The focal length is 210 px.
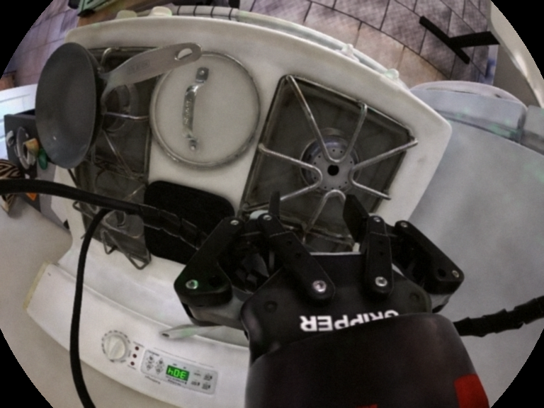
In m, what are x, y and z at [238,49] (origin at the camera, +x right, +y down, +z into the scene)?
(-0.044, -0.204, 0.216)

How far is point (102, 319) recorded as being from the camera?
0.277m

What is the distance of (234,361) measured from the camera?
0.320m

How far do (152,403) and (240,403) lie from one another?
0.309 metres

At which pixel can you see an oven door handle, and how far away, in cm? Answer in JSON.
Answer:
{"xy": [287, 25], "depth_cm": 28.8}

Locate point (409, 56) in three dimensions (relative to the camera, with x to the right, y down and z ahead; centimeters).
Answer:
(84.8, -91.0, 83.5)

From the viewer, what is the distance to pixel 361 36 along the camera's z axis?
82.3 cm

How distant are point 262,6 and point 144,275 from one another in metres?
1.350

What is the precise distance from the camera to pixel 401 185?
30.0cm

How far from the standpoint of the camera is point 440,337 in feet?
0.093

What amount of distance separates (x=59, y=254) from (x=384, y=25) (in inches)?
79.81

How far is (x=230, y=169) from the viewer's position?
30.1 cm

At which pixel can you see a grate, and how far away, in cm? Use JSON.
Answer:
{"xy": [114, 241], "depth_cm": 34.1}

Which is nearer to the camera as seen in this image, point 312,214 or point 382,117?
point 382,117

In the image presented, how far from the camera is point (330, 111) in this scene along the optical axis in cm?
27.5

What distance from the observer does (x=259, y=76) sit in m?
0.236

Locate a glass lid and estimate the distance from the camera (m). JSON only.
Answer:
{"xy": [185, 117], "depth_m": 0.216}

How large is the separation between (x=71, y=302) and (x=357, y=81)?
0.677 m

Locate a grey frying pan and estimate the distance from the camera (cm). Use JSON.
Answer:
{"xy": [73, 93], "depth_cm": 19.6}

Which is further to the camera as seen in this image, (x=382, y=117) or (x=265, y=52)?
(x=382, y=117)

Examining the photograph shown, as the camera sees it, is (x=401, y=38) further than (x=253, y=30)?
Yes
